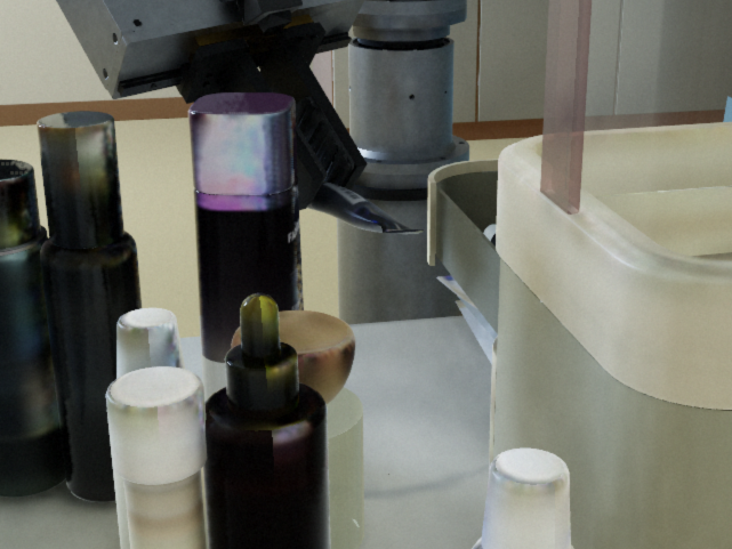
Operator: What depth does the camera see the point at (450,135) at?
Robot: 108.7 cm
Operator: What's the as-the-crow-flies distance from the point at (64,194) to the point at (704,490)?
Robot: 25.9 cm
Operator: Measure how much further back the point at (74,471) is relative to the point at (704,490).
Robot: 13.4 cm
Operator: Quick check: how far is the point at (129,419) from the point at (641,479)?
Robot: 16.3 cm
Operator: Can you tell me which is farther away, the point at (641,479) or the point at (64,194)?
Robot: The point at (64,194)
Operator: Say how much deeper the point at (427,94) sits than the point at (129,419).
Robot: 69.1 cm
